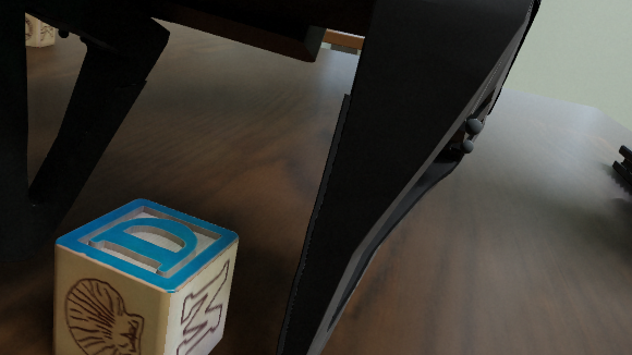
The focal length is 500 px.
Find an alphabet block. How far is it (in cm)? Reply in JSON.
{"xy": [133, 285], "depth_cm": 9.7}
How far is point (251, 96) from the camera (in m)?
0.39
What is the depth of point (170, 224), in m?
0.12
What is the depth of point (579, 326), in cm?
16.6
